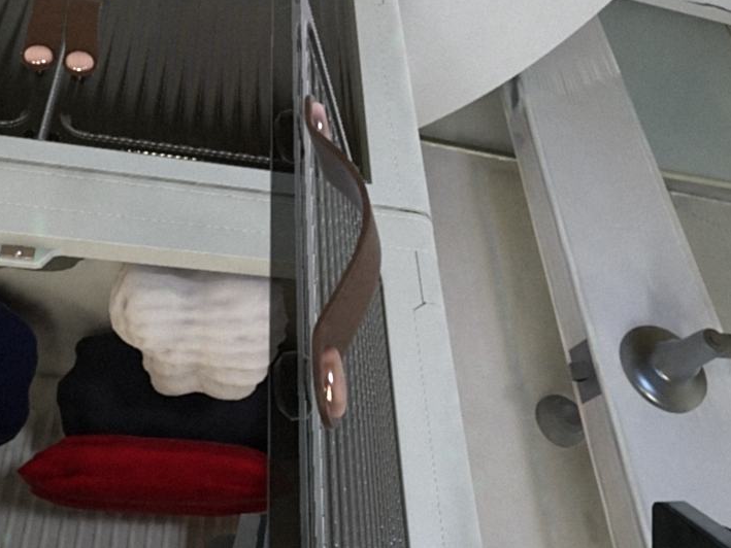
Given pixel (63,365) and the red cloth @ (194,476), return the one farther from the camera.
Pixel (63,365).
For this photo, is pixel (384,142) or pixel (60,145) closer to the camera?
Pixel (60,145).
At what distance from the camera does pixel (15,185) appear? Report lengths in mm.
319 mm.
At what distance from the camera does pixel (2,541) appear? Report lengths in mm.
455 mm.
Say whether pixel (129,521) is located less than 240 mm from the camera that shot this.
No.
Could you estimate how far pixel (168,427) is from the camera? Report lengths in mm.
424 mm.
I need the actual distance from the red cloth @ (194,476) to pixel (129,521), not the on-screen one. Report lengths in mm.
146 mm.
